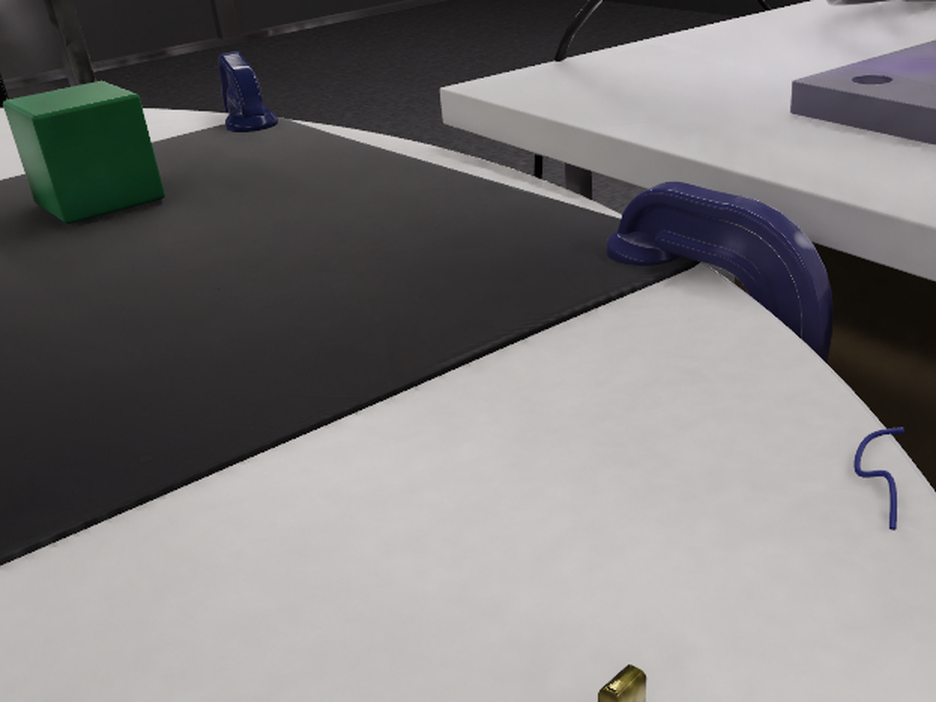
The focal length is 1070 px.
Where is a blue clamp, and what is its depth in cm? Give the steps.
Location: (715, 238)
Edges: (629, 203), (832, 300)
Size in pixels = √((832 − 629)² + (300 − 203)²) = 225 px
Real size ≈ 8.5 cm
Depth = focal length × real size / size in pixels = 1070 × 8.5 / 225 = 40.4 cm
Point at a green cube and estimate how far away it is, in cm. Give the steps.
Location: (110, 164)
Edges: (22, 166), (148, 133)
Size in pixels = √((148 − 22)² + (166 − 133)²) = 130 px
Real size ≈ 6.6 cm
Depth = focal length × real size / size in pixels = 1070 × 6.6 / 130 = 54.3 cm
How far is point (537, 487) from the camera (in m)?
0.288
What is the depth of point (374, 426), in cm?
32.3
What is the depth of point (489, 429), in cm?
31.7
